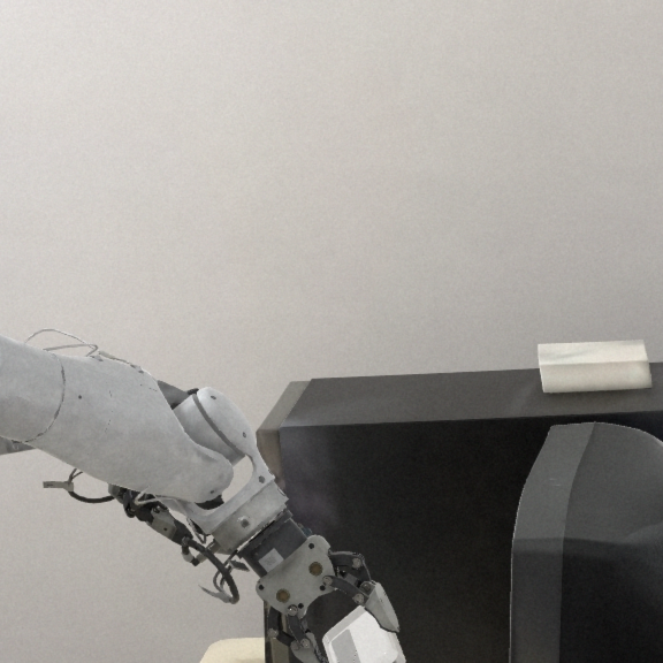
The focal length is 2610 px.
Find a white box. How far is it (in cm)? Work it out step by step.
Pixel: (604, 370)
Edge pixels: (539, 368), (649, 364)
Size in the image = sqrt((649 - 539)^2 + (368 - 364)^2) = 110 px
Actual size ≈ 11.9 cm
Distance from the camera = focal length * actual size / size in the image = 2610 * 11.9 / 110 = 282.4 cm
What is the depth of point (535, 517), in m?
2.45
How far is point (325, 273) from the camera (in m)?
4.30
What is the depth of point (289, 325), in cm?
433.9
